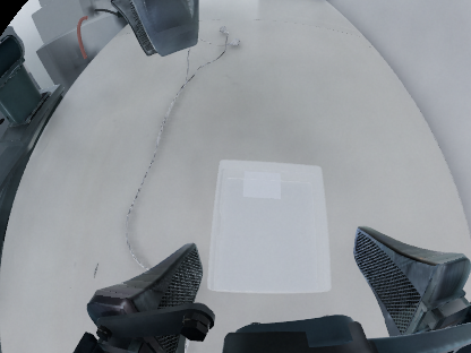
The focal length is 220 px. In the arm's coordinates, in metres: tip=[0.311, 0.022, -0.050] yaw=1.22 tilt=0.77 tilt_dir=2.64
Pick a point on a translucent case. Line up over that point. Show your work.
Translucent case: pixel (284, 222)
Where the gripper would land: (272, 257)
Offset right in the image ≈ 0.013 m
Offset up in the image ≈ 0.026 m
Image right, in the arm's axes = (cos(yaw), sin(yaw)) = (cos(1.22), sin(1.22)) = (0.344, 0.939)
Image up, in the arm's axes = (-sin(yaw), cos(yaw)) = (-0.939, 0.344)
Move = offset right * image right + offset up * image up = 0.013 * (0.344, 0.939) + 0.026 * (-0.939, 0.344) = (-0.020, 0.021) m
Goal = tip + move = (0.311, 0.022) + (-0.020, 0.021) = (0.291, 0.043) m
Distance to move = sqrt((-0.020)^2 + 0.021^2) = 0.029 m
Lined up to begin with (within 0.02 m)? 0.029 >= 0.02, so no
